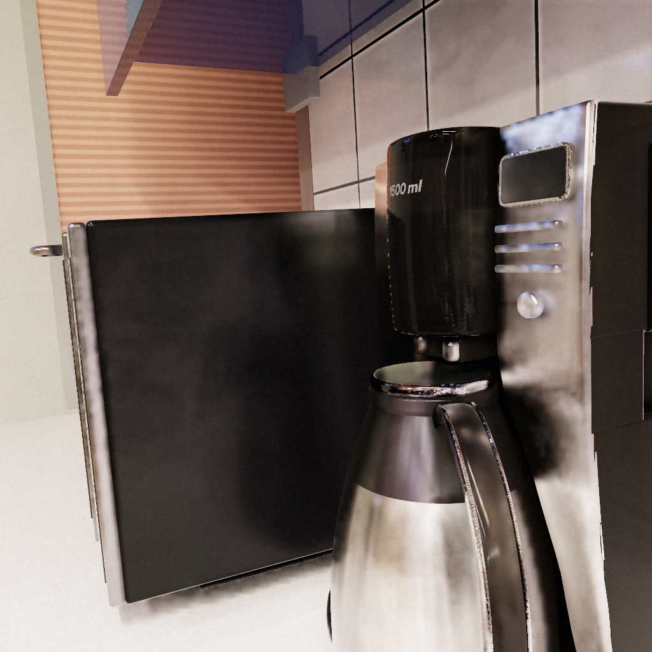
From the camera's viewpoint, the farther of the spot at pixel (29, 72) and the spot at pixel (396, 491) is the spot at pixel (29, 72).
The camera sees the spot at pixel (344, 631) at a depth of 38 centimeters.
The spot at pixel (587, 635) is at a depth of 35 centimeters.
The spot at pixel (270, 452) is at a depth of 51 centimeters.
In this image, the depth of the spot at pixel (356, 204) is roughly 102 centimeters.
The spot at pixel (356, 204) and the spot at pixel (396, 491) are 73 centimeters apart.
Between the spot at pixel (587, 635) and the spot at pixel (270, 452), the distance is 27 centimeters.
